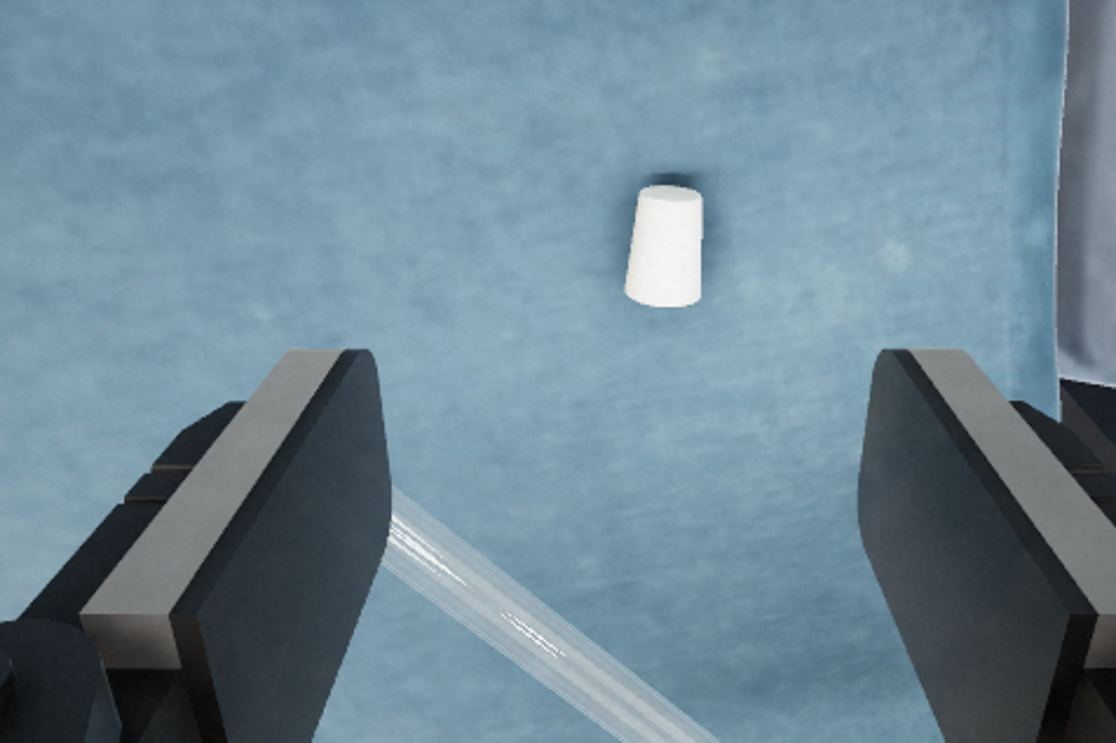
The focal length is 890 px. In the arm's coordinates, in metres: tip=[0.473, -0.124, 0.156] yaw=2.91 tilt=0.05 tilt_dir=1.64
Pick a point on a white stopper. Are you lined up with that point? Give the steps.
White stopper: at (652, 251)
Where the gripper would land: (608, 91)
Gap right in the image ≈ 0.010 m
Gap up in the image ≈ -0.036 m
Image right, in the arm's axes = (cos(yaw), sin(yaw)) = (cos(2.91), sin(2.91)) = (-0.973, 0.230)
Image up, in the arm's axes = (-sin(yaw), cos(yaw)) = (-0.230, -0.973)
Move = gap right × image right + gap up × image up = 0.010 × (-0.973, 0.230) + (-0.036) × (-0.230, -0.973) = (-0.001, 0.037) m
New position = tip + move = (0.473, -0.124) + (-0.001, 0.037) = (0.472, -0.087) m
Length of the move = √((-0.001)² + 0.037²) = 0.037 m
Lined up (within 0.02 m)? 0.037 ≥ 0.02, so no
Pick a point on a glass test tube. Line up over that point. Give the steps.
Glass test tube: at (432, 570)
Where the gripper would land: (608, 91)
Gap right in the image ≈ -0.053 m
Gap up in the image ≈ -0.138 m
Image right, in the arm's axes = (cos(yaw), sin(yaw)) = (cos(2.91), sin(2.91)) = (-0.973, 0.230)
Image up, in the arm's axes = (-sin(yaw), cos(yaw)) = (-0.230, -0.973)
Move = gap right × image right + gap up × image up = -0.053 × (-0.973, 0.230) + (-0.138) × (-0.230, -0.973) = (0.083, 0.122) m
New position = tip + move = (0.473, -0.124) + (0.083, 0.122) = (0.556, -0.002) m
Length of the move = √(0.083² + 0.122²) = 0.148 m
Lined up before the move (within 0.02 m)? 0.148 ≥ 0.02, so no
